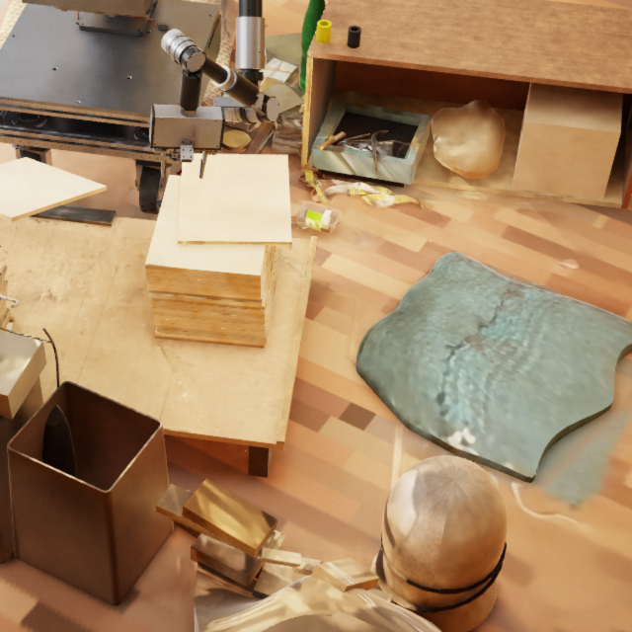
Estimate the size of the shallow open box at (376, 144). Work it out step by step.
True span ≈ 28.9 cm
Opposite edges: (318, 134), (422, 152)
Span in the image = √((422 − 318)² + (152 − 134)²) = 106 px
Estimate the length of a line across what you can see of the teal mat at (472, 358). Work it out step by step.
True span ≈ 56.8 cm
Opposite edges: (377, 321), (606, 412)
Span in the image = √((606 − 377)² + (412 − 321)²) = 246 px
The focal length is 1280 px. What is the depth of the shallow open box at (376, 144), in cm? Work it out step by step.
Depth = focal length × true span ÷ span in the image = 1280 × 28.9 ÷ 106 = 349.0 cm
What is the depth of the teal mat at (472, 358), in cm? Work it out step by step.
Depth = focal length × true span ÷ span in the image = 1280 × 56.8 ÷ 246 = 295.5 cm
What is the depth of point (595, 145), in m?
3.38
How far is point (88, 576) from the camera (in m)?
2.47
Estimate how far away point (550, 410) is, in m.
2.88
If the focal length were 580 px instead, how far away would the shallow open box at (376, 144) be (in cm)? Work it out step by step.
Depth = focal length × true span ÷ span in the image = 580 × 28.9 ÷ 106 = 158.1 cm
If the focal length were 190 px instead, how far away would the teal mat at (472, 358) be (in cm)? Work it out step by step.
Depth = focal length × true span ÷ span in the image = 190 × 56.8 ÷ 246 = 43.9 cm
